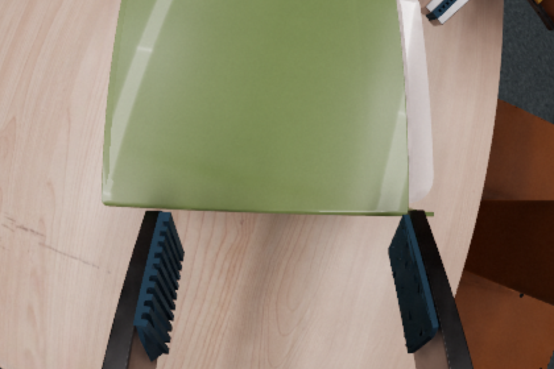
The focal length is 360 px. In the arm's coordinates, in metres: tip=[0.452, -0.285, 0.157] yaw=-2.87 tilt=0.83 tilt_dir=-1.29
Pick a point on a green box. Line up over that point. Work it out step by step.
Green box: at (207, 113)
Going straight down, the gripper lands at: (281, 214)
Error right in the image: about -0.031 m
Error up in the image: about 0.046 m
Image right, in the arm's axes = (cos(yaw), sin(yaw)) = (cos(-2.87), sin(-2.87)) = (-0.963, -0.268)
Image up, in the arm's axes = (-sin(yaw), cos(yaw)) = (0.268, -0.963)
Move = error right * image right + error up * image up = -0.031 * (-0.963, -0.268) + 0.046 * (0.268, -0.963) = (0.042, -0.036) m
Target = tip + move = (0.452, -0.285) + (0.042, -0.036) = (0.494, -0.321) m
Length of the move = sqrt(0.042^2 + (-0.036)^2) = 0.055 m
Lined up before the move (within 0.02 m)? 0.055 >= 0.02, so no
